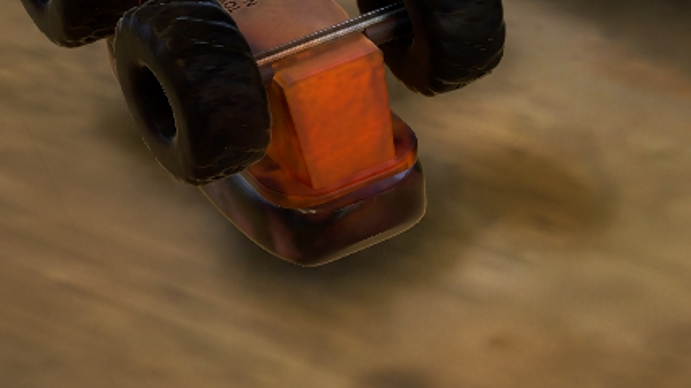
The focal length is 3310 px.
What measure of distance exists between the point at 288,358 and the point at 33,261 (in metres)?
0.046

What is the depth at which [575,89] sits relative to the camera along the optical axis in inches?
20.88

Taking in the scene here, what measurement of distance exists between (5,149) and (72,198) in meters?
0.017

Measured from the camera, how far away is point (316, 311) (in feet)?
1.601

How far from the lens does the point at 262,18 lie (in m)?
0.489

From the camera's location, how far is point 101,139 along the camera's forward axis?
523 mm

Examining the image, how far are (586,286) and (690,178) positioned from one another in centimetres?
3.1

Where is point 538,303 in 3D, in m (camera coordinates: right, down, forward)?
(0.028, 0.016, 0.488)

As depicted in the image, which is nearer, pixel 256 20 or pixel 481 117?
pixel 256 20

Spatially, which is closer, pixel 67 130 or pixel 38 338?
pixel 38 338

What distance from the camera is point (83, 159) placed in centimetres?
51.9

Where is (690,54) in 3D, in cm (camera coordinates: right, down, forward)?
(5.6, -2.3, 53.7)

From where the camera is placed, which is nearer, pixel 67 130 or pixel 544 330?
pixel 544 330

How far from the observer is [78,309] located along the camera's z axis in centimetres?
49.0

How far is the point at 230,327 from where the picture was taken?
1.593ft

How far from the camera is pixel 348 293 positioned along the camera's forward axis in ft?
1.611
